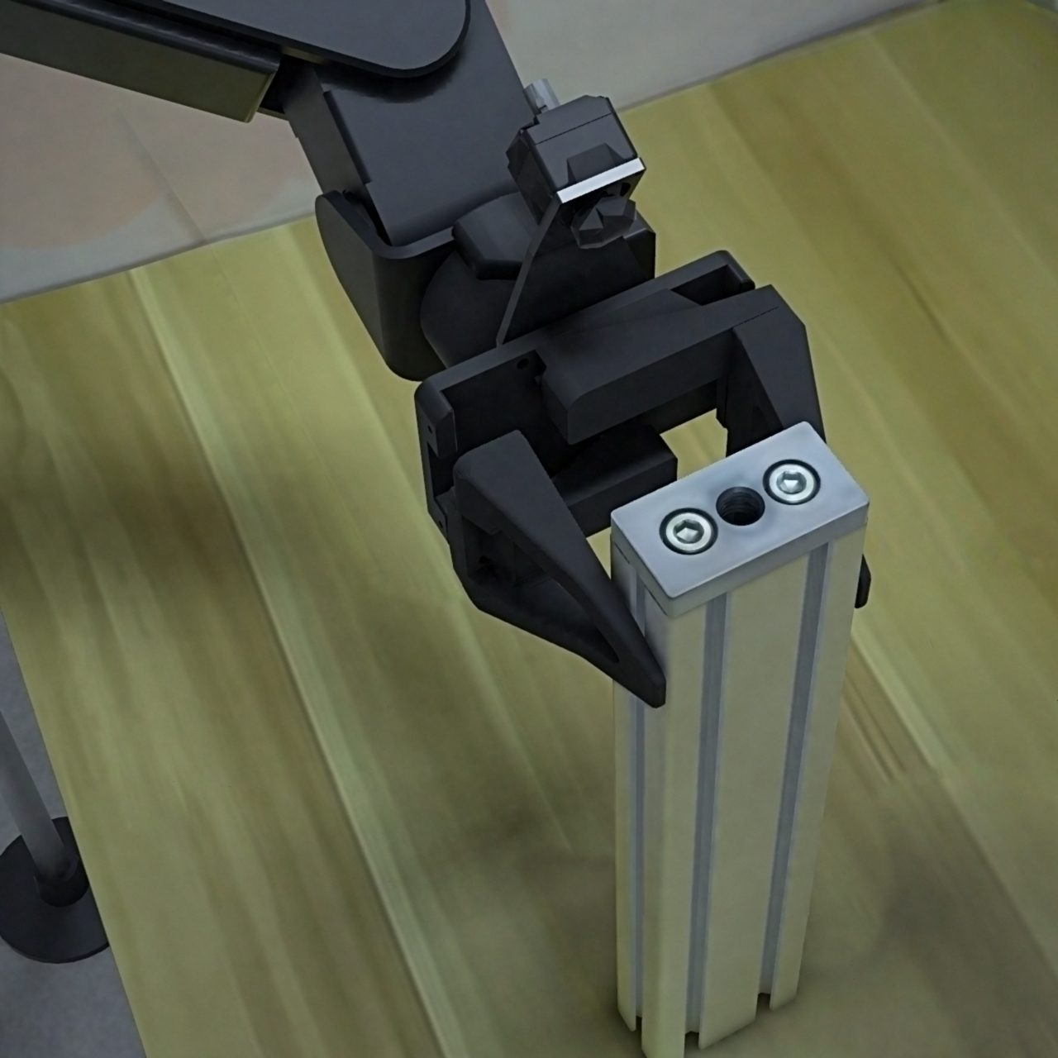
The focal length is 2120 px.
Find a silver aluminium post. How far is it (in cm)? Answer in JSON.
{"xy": [733, 594], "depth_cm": 53.5}
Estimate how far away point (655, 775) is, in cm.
59.9
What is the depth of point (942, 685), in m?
0.860
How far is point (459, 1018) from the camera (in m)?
0.785
